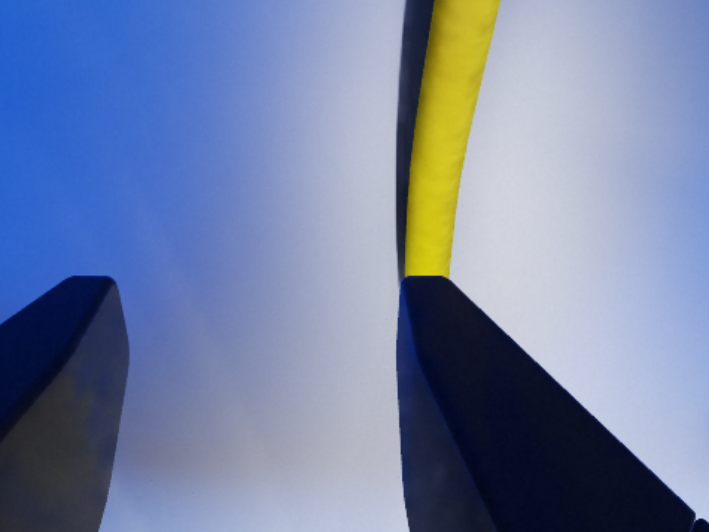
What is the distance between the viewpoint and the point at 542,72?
0.444 ft

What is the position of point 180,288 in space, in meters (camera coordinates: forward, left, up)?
(0.182, 0.034, -0.004)

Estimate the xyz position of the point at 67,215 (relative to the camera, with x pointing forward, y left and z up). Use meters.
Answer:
(0.162, 0.050, 0.009)

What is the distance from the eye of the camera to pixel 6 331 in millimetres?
69

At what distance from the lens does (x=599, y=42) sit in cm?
13.1

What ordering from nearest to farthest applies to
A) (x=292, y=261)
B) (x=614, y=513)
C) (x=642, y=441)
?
(x=614, y=513) → (x=292, y=261) → (x=642, y=441)

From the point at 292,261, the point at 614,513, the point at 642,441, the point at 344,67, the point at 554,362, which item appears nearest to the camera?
the point at 614,513

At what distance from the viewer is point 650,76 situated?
13.7 centimetres

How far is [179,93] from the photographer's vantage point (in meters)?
0.138

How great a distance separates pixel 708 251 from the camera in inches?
6.84

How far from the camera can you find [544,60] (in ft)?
0.438

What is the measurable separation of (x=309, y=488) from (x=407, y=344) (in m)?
0.206

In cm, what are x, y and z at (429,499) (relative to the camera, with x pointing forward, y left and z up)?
(6.7, -0.5, -1.7)

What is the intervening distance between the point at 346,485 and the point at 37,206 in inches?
5.59

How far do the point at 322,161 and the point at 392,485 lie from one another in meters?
0.144

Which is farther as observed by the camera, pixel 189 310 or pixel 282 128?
pixel 189 310

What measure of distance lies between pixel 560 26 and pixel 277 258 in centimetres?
7.0

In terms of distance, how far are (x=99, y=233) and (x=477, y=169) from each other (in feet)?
0.224

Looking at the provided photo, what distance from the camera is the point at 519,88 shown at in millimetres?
138

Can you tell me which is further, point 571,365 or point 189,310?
point 571,365

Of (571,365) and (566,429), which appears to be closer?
(566,429)

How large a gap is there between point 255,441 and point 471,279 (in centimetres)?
9.0

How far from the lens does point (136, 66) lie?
5.24 inches
